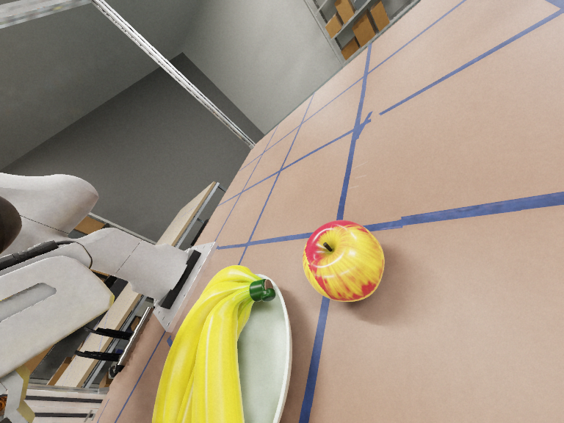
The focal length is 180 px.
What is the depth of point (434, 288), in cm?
14.5
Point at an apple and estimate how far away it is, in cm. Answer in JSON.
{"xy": [348, 265], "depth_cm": 14.4}
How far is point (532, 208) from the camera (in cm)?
13.1
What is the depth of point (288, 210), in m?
0.379
